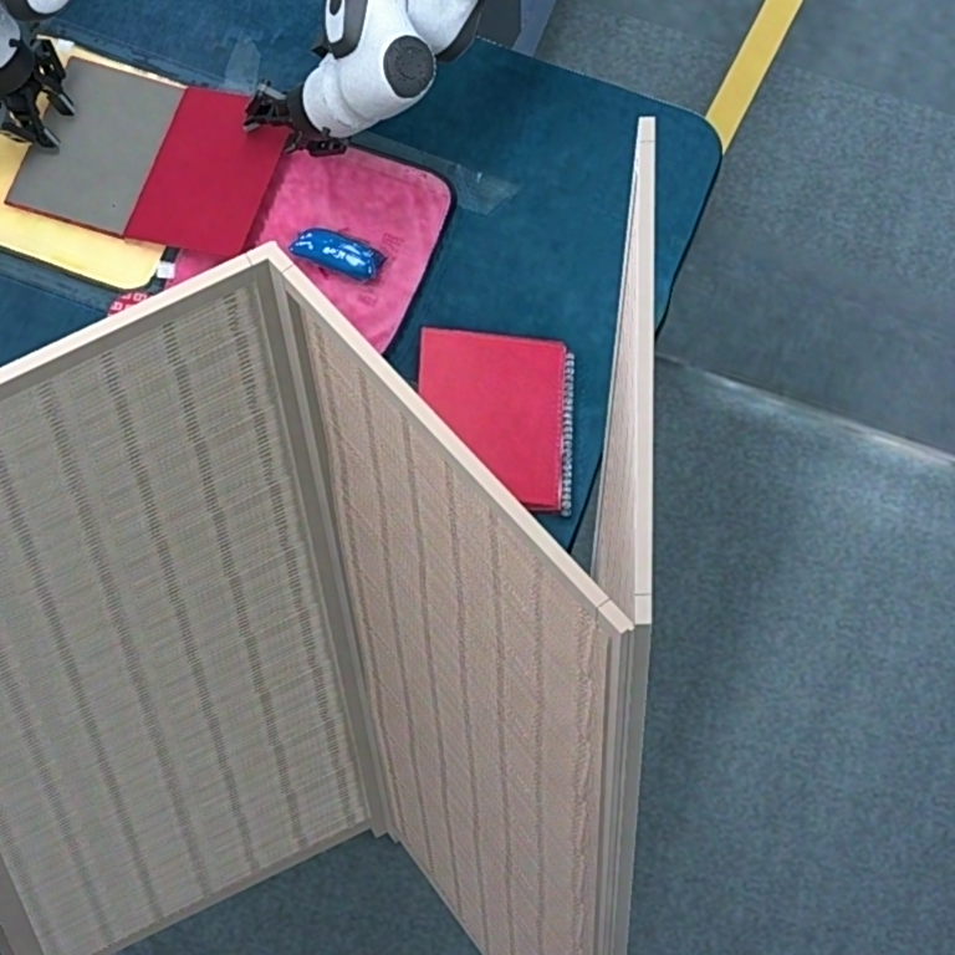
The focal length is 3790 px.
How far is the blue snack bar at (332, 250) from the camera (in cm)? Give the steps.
Physical size ≈ 10.4 cm
Edge pixels: (297, 237), (377, 268)
Size in pixels = sqrt((377 - 297)^2 + (268 - 237)^2) = 86 px
Distance from the camera = focal length * physical size / size in pixels = 3790 * 10.4 / 86 = 458.3 cm
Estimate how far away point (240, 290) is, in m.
3.580
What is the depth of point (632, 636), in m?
3.396
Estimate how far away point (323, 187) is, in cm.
464.8
